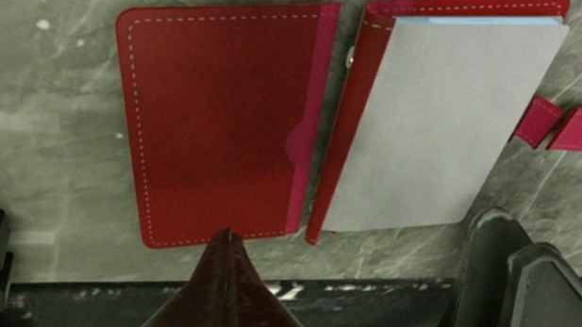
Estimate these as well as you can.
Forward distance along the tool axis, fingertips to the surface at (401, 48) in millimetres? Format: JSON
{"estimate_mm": 46}
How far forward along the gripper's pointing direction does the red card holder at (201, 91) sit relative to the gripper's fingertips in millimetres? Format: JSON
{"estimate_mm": 38}
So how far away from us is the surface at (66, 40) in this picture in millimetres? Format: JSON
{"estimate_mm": 130}
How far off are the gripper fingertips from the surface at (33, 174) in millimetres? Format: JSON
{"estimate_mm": 72}
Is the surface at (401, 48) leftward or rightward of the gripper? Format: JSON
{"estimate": "right"}
